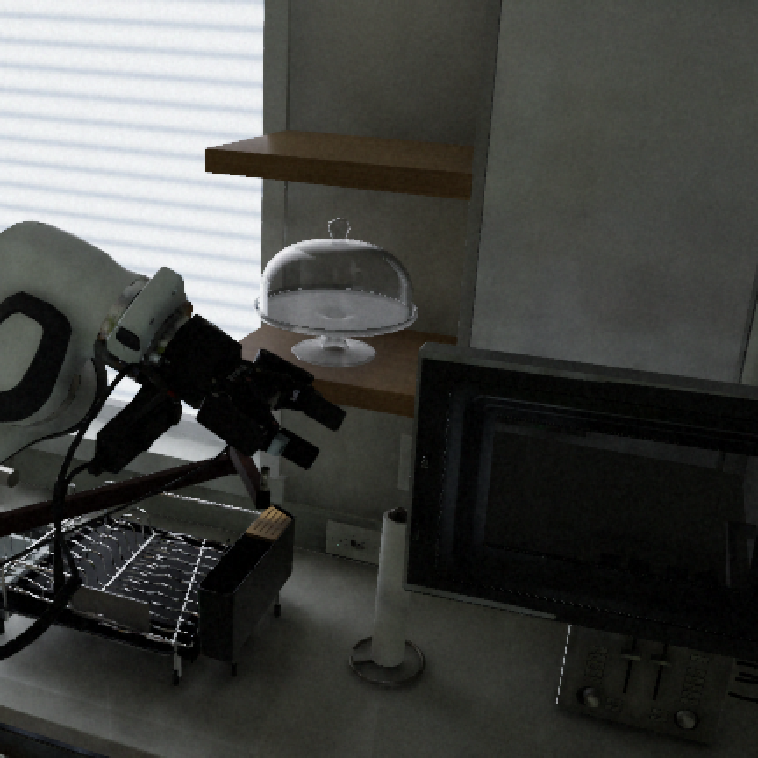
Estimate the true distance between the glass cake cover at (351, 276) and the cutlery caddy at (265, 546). 63 centimetres
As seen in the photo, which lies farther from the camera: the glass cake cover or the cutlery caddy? The cutlery caddy
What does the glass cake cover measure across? 24 centimetres
